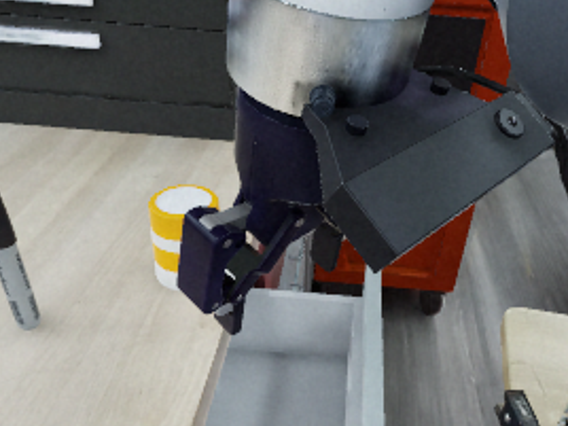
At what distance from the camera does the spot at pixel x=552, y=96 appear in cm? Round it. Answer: 16 centimeters
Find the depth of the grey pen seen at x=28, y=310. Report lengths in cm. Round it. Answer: 49 centimeters
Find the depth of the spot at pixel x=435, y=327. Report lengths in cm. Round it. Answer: 177 centimeters
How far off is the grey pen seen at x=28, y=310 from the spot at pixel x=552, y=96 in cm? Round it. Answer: 46 centimeters
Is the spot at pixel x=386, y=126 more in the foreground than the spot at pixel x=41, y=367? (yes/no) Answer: Yes
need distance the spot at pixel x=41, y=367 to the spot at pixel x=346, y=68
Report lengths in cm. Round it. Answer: 38 centimeters
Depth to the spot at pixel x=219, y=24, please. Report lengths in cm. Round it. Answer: 80 centimeters
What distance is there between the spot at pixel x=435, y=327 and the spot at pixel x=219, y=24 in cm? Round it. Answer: 131 centimeters
